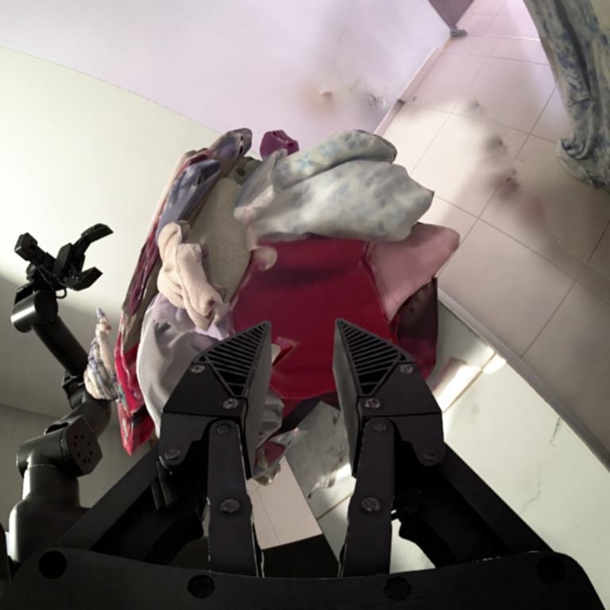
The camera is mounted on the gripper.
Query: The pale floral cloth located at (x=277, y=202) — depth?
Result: ~31.2 cm
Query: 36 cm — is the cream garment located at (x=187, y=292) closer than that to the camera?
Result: Yes
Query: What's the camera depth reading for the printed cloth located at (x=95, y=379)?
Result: ~37.7 cm
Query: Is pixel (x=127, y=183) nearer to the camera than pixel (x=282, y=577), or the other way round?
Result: Pixel (x=282, y=577)
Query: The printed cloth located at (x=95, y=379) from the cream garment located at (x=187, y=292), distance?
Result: ~25.9 cm
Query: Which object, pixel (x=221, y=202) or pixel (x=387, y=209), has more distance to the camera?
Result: Pixel (x=221, y=202)
